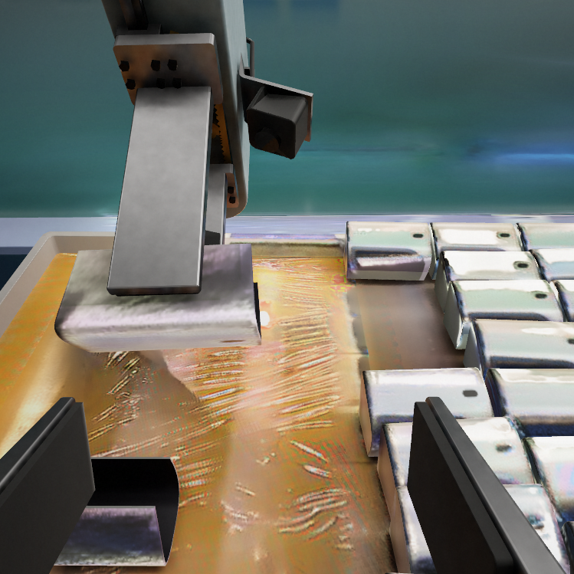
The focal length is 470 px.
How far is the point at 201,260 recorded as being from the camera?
0.156 m

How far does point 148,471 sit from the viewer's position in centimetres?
23.8

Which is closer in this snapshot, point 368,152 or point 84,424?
point 84,424

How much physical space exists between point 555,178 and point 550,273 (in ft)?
0.831

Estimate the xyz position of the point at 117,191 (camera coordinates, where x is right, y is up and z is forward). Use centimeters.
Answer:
(-18.8, 10.6, 52.5)

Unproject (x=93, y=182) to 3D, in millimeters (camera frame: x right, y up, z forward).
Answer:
(-222, 119, 541)

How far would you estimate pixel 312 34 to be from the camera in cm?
114.2

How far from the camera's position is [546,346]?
0.279m

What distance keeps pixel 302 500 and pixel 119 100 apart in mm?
726

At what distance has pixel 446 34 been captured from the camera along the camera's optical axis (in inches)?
43.87

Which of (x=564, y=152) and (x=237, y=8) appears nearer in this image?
(x=237, y=8)

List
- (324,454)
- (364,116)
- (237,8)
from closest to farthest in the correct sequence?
(237,8), (324,454), (364,116)

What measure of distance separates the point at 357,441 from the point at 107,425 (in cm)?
14.6

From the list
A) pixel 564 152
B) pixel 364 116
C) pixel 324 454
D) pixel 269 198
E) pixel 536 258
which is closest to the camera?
pixel 324 454

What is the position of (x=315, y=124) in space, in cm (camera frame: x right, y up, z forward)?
(4.0, 23.1, 67.5)

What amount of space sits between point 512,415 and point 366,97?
63.9cm

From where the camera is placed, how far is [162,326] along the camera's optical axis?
151mm

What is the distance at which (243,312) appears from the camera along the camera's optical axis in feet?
0.499

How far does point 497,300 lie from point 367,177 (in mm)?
271

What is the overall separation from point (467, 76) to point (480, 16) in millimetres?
595

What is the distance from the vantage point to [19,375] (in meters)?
0.309

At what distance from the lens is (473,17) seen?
4.191 feet

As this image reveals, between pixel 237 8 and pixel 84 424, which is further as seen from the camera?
pixel 237 8
